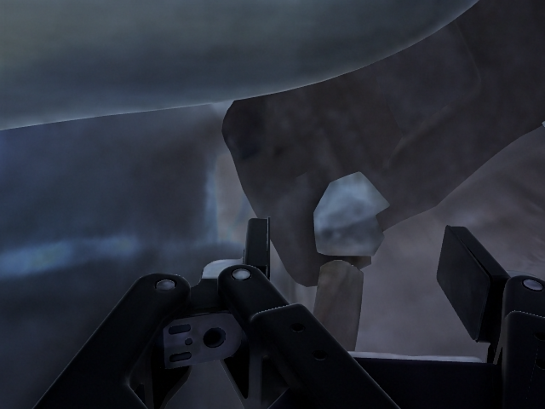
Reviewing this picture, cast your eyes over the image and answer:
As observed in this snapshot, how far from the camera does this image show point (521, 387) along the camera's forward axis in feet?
0.268

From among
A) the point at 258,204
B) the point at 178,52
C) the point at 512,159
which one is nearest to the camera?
the point at 178,52

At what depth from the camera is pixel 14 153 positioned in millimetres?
123

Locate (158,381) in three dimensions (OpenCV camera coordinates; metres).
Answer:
(-0.028, 0.043, 0.116)

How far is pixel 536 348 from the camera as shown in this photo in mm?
91

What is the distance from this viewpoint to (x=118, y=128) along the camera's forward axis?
0.617 feet

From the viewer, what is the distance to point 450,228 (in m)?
0.159

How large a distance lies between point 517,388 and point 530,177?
0.323 metres

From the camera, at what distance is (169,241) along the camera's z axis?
191mm

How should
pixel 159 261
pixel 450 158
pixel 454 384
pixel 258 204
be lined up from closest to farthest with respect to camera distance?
pixel 454 384, pixel 159 261, pixel 258 204, pixel 450 158

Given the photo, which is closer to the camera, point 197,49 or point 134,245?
point 197,49

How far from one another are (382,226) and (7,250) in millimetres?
274

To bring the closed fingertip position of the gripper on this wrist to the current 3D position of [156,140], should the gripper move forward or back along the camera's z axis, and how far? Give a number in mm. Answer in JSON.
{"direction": "forward", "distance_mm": 51}

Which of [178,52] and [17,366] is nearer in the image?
[178,52]

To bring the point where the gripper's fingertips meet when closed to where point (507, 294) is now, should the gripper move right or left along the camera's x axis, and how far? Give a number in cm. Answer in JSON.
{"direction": "right", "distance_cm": 2.9}

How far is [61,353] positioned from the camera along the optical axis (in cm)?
11.6

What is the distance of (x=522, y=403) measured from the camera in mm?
78

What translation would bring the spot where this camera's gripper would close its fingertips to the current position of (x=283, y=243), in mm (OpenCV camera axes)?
(-23, 10, 103)

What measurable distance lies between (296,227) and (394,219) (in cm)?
10.6

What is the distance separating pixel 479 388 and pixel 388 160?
9.77 inches

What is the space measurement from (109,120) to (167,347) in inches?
4.04

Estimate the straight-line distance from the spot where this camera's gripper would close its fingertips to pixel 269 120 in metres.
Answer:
0.143

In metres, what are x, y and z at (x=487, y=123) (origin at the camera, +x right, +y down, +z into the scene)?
(0.174, -0.065, 0.385)

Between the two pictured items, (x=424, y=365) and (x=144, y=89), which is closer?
(x=144, y=89)

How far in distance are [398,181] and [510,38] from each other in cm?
15.6

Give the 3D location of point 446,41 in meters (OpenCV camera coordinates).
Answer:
(0.124, -0.116, 0.339)

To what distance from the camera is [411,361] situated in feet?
0.317
